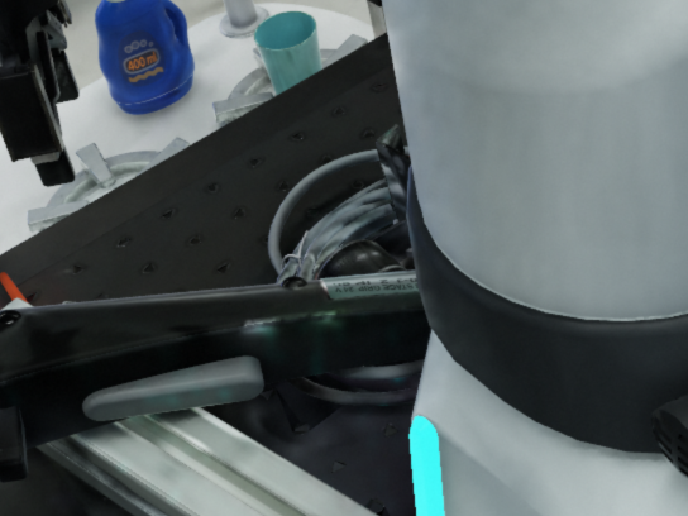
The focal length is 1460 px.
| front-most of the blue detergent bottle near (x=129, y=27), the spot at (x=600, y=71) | spot at (x=600, y=71) |
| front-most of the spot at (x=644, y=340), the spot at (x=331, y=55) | spot at (x=644, y=340) |
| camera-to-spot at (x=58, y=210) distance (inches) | 43 |
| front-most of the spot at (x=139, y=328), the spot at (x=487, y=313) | spot at (x=487, y=313) |
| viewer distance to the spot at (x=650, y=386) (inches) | 14 |
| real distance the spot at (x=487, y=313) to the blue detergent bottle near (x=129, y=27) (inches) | 32 |
